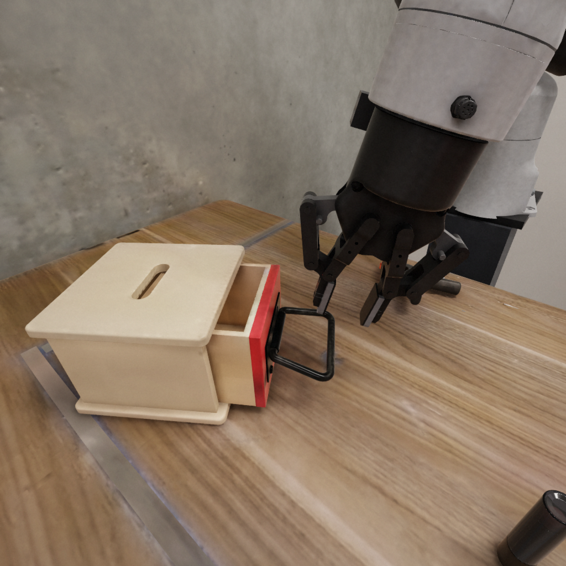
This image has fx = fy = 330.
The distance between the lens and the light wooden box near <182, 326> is 10.3 inches.
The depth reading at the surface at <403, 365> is 14.4 inches.
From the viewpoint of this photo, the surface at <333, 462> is 11.1 inches away.
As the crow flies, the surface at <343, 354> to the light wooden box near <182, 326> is 7.7 inches.
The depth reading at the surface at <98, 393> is 12.4 inches.
